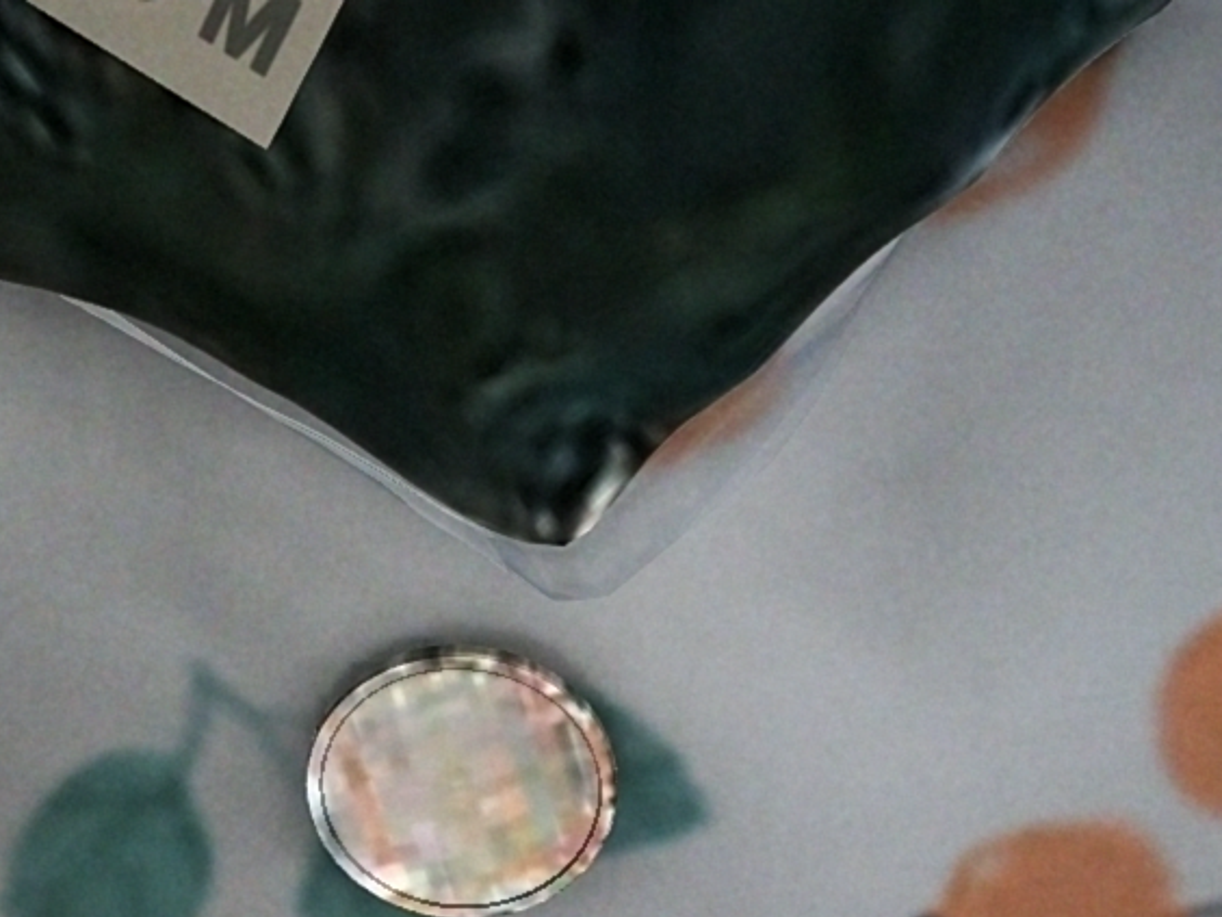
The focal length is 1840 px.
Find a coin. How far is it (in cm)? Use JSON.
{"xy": [525, 805], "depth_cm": 14.7}
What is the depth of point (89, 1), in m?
0.099
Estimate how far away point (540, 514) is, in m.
0.123
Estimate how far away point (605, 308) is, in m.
0.113
